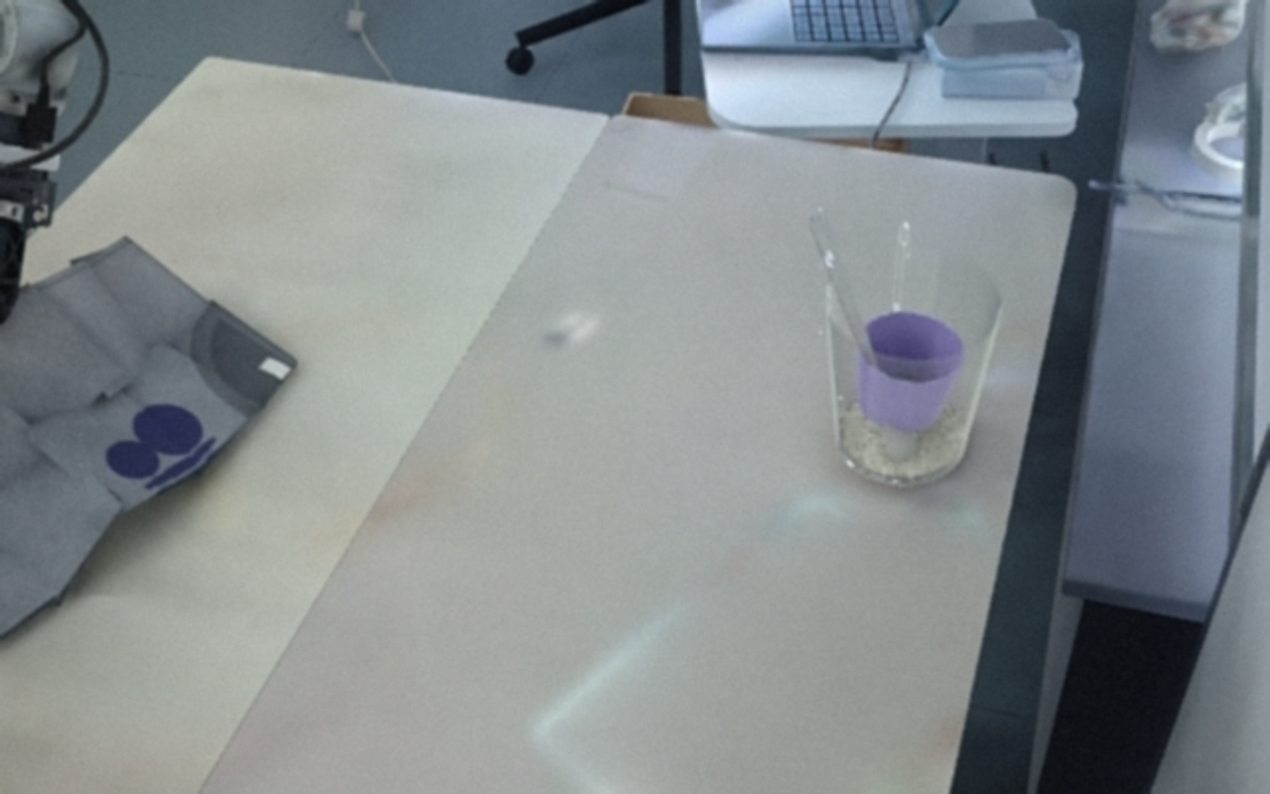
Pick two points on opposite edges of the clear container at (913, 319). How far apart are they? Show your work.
True span: about 16.3 cm
Endpoints: (902, 222), (932, 479)
Span in the image = sqrt((932 - 902)^2 + (479 - 222)^2) = 259 px
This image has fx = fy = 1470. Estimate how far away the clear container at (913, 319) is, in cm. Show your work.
Depth = focal length * true span / span in the image = 1470 * 16.3 / 259 = 92.5 cm
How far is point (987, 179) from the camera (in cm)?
115.1
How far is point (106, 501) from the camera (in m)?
0.907
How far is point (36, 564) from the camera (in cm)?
91.4
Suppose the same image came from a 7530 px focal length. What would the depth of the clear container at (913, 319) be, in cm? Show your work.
Depth = focal length * true span / span in the image = 7530 * 16.3 / 259 = 473.9 cm
